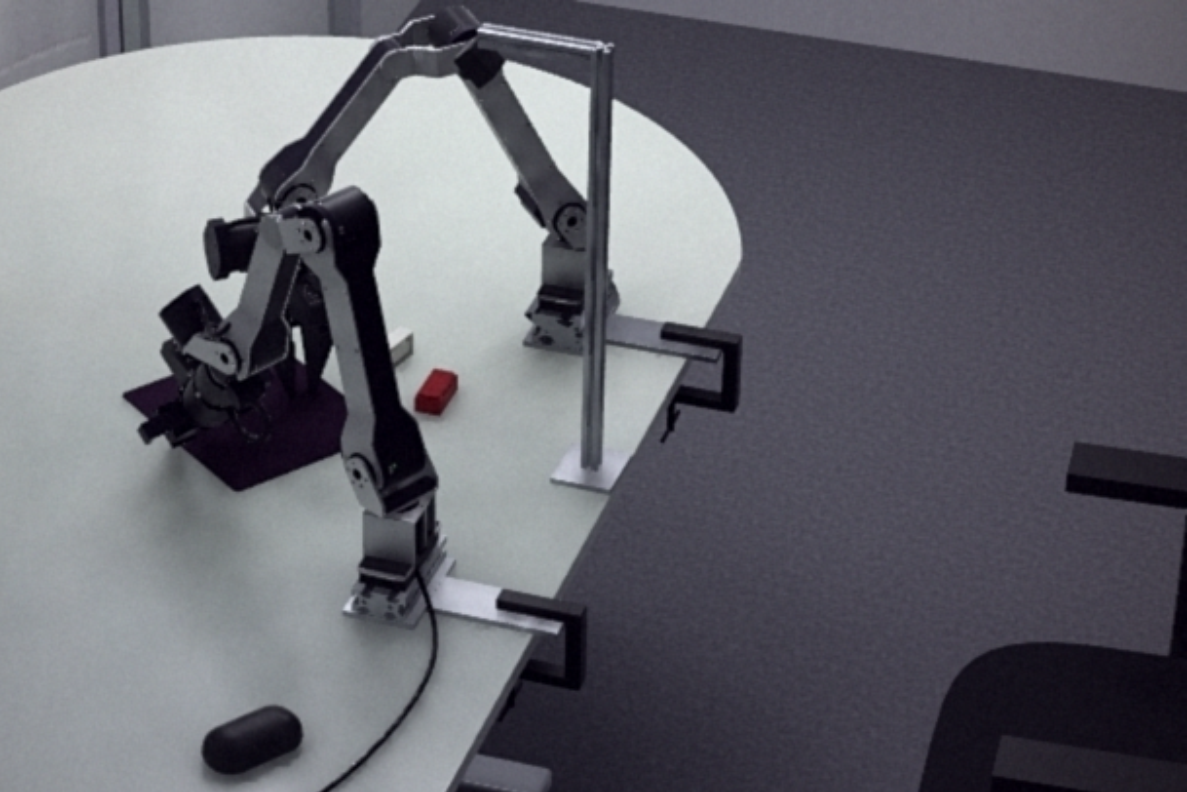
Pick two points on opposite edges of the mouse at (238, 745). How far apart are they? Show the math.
Real span ≈ 10.5 cm
Endpoints: (204, 760), (300, 719)
Span in the image = √((300 - 204)² + (760 - 719)²) = 104 px
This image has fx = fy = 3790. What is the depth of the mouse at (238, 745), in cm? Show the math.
Depth = focal length · real span / span in the image = 3790 · 10.5 / 104 = 382.6 cm
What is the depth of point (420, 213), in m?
4.70
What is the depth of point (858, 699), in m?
5.09
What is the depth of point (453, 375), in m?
4.32
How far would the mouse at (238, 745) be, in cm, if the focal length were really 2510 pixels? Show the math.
Depth = focal length · real span / span in the image = 2510 · 10.5 / 104 = 253.4 cm
